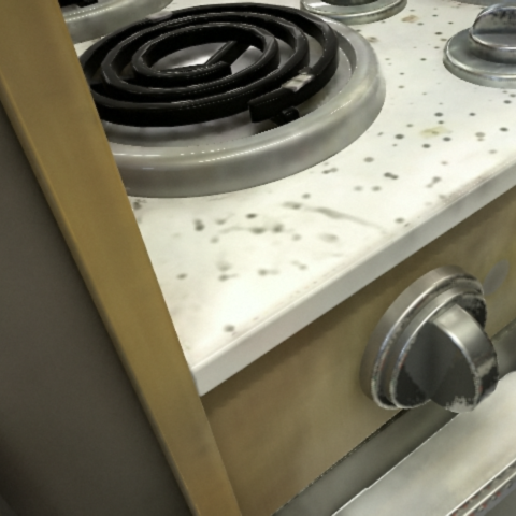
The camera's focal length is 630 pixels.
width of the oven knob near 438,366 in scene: 3.1 centimetres
